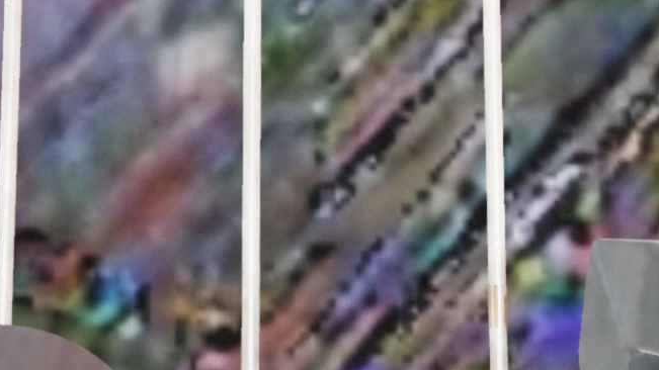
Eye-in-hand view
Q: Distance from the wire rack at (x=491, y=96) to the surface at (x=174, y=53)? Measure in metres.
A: ~0.074 metres
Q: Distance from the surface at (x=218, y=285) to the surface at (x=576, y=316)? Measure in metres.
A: ~0.052 metres
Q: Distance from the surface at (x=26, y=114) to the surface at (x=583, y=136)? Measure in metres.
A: ~0.083 metres
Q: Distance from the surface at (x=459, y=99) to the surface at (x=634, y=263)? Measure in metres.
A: ~0.077 metres
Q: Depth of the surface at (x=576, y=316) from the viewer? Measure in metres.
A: ~0.189 metres
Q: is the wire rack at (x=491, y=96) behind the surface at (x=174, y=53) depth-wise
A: No
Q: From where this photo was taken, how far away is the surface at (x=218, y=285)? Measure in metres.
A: ~0.185 metres
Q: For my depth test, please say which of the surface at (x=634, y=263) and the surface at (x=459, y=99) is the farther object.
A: The surface at (x=459, y=99)
